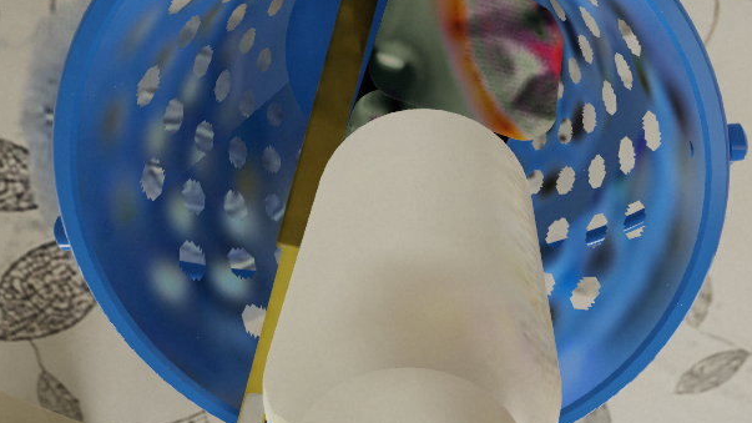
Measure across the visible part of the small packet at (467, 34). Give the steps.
Actual size ≈ 4.9 cm
Edge pixels: (385, 6), (560, 66)
Apparent size = √((560 - 385)² + (66 - 6)²) = 185 px
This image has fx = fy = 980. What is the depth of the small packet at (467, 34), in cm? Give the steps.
Depth = focal length × actual size / apparent size = 980 × 4.9 / 185 = 26.0 cm
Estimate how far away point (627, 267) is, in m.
0.23
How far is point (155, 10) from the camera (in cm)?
20.3
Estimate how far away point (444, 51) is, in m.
0.26
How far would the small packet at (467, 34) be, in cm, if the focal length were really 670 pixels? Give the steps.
Depth = focal length × actual size / apparent size = 670 × 4.9 / 185 = 17.7 cm
